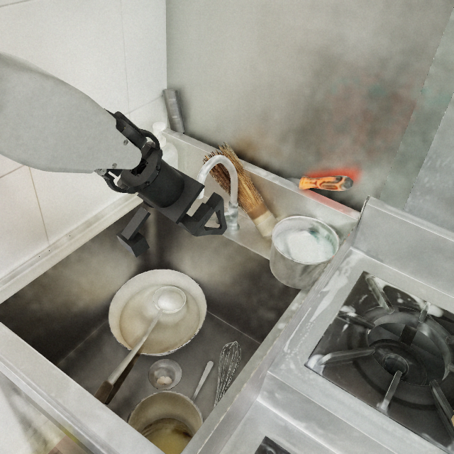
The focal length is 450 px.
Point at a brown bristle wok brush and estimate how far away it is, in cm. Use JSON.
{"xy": [247, 191], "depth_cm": 112.8}
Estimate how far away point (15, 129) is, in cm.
41.0
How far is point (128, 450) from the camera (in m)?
0.763
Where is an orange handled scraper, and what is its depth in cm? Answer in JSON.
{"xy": [331, 183], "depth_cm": 102.0}
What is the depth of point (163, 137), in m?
1.182
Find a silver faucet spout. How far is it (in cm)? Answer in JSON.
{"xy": [210, 162], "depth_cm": 96.6}
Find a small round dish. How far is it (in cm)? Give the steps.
Location: (162, 370)
Opposite edges: (148, 374), (181, 374)
Span in pixels = 181 − 148 = 33 px
Real span ≈ 9.2 cm
Distance = focal length × real span ÷ span in pixels = 450 × 9.2 ÷ 33 = 125.5 cm
